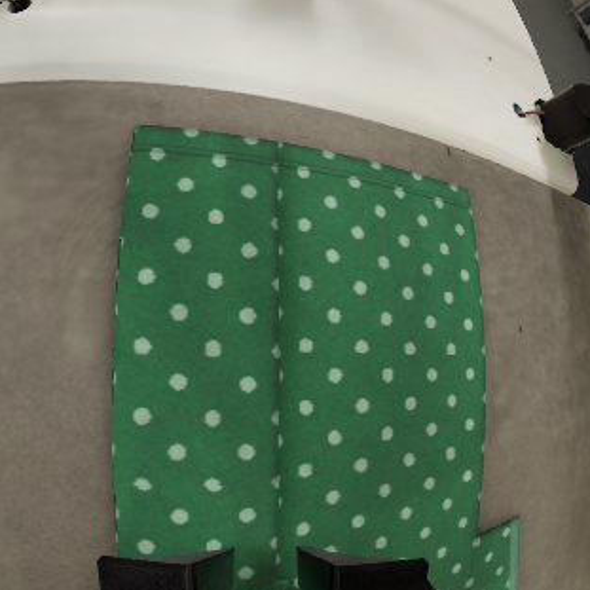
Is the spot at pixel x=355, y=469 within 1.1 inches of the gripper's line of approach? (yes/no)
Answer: no
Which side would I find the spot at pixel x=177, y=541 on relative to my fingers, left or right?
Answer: left
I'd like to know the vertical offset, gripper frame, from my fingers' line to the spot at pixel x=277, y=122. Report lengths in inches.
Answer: 10 inches up
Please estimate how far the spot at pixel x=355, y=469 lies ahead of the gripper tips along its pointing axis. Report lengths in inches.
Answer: 2 inches
